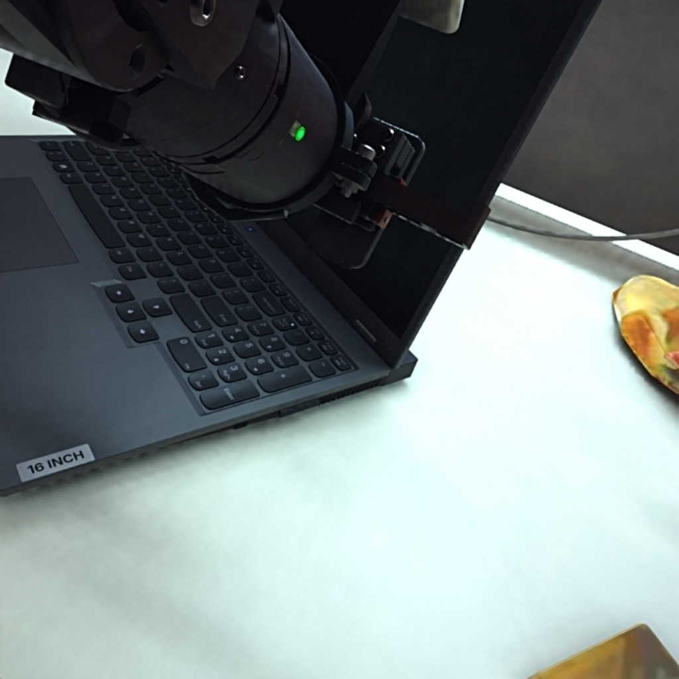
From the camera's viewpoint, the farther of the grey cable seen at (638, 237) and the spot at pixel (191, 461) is the grey cable seen at (638, 237).
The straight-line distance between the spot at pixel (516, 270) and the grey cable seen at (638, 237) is seventeen centimetres.
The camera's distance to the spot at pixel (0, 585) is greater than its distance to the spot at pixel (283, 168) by five centimetres.
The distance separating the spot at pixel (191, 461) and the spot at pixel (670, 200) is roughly sixty-three centimetres.
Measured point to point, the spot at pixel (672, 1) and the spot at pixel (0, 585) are seventy-three centimetres apart.
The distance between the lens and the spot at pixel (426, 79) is thirty-six centimetres.
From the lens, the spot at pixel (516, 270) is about sixty-two centimetres away.
